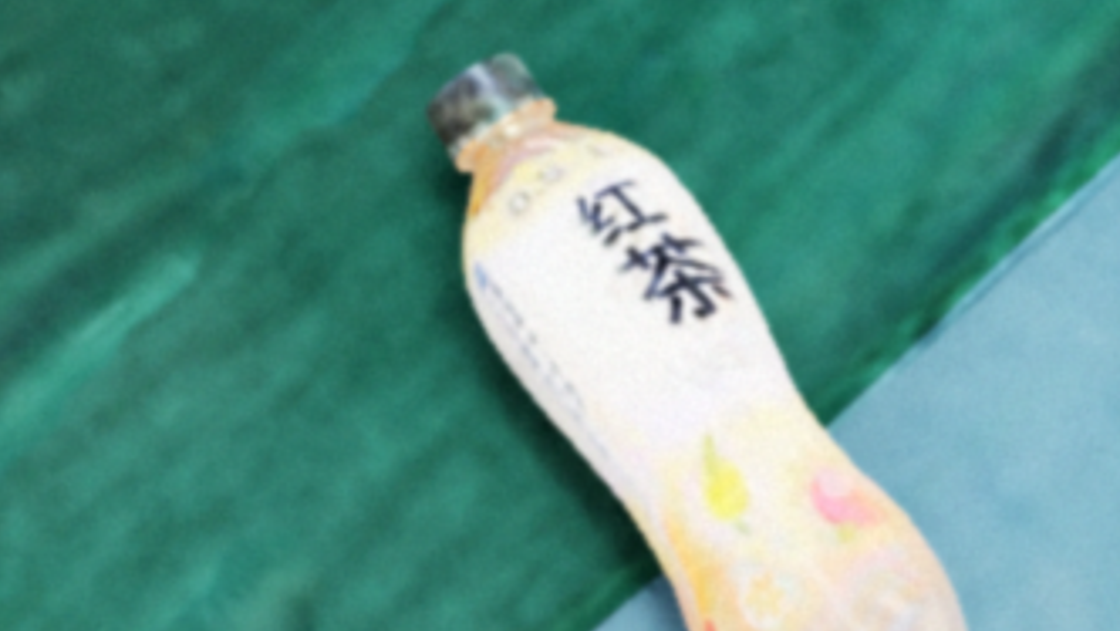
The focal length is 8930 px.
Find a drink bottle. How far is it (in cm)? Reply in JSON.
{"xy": [750, 501], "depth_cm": 231.1}
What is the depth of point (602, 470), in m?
2.342
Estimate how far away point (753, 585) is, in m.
2.305
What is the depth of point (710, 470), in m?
2.316
